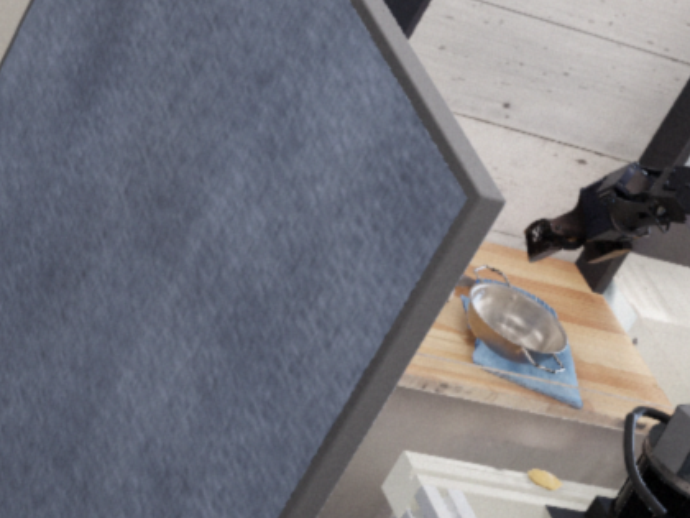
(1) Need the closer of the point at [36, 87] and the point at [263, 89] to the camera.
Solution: Should be the point at [263, 89].
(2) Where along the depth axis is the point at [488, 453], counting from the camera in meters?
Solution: It's roughly 2.33 m from the lens.
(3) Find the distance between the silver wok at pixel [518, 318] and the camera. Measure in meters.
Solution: The depth is 2.36 m.
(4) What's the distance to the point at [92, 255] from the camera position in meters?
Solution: Roughly 2.43 m.
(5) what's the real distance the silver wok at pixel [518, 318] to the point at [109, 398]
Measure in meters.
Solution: Somewhere around 0.37 m.
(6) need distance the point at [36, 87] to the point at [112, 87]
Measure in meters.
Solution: About 0.17 m, straight-line.
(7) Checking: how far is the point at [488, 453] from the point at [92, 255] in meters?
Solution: Close to 0.41 m.
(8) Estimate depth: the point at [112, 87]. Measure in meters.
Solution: Its depth is about 2.47 m.
